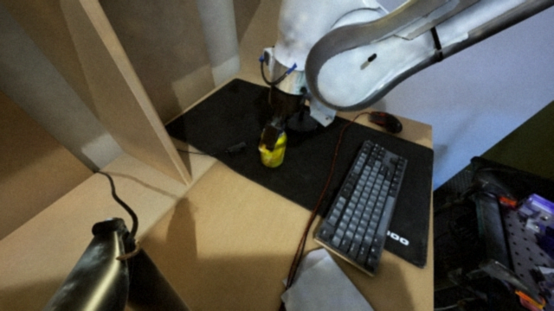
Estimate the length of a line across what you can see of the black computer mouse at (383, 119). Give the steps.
Real size ≈ 11.9 cm
Edges: (371, 113), (402, 129)
Size in the image = √((402 - 371)² + (129 - 113)²) = 35 px
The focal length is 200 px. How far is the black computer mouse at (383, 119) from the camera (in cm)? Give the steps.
Distance = focal length × real size / size in the image = 200 × 11.9 / 35 = 68.0 cm
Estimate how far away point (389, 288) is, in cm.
39.7
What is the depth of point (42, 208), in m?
0.46
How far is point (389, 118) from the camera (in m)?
0.69
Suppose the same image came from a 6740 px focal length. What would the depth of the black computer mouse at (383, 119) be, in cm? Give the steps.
Distance = focal length × real size / size in the image = 6740 × 11.9 / 35 = 2291.6 cm
